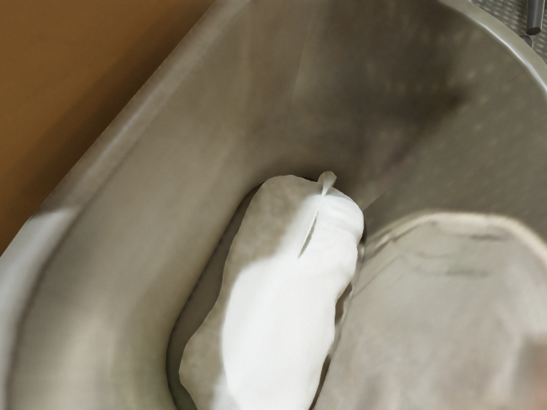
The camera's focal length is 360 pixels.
Operator: Find the real distance, not the image one, between the spot at pixel 379,57 and the white cloth at pixel 279,261. Answer in inches. Format: JSON
Robot: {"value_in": 11.6}
Operator: depth from camera for the white cloth at pixel 279,261
Answer in inches. Format: JSON
Robot: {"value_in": 19.1}
Operator: Compared with the spot at pixel 336,29, is the spot at pixel 238,189 farther from the camera? Format: JSON
Robot: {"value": true}
Operator: How far does the spot at pixel 379,57 lie from the point of view of this shot, in inches? Format: JSON
Robot: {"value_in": 17.7}
Operator: 20 inches — is the spot at pixel 430,333 closer than that to the camera? Format: JSON
Robot: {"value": true}
Operator: Distance from camera to the spot at pixel 199,373: does it exceed 28 inches? Format: JSON
Robot: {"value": false}
Operator: Estimate depth: the spot at pixel 269,286. Answer in inches. Format: JSON
Robot: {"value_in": 18.3}
Operator: How far is the spot at pixel 374,346 from where the picture was taken, in inches? Format: JSON
Robot: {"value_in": 17.6}
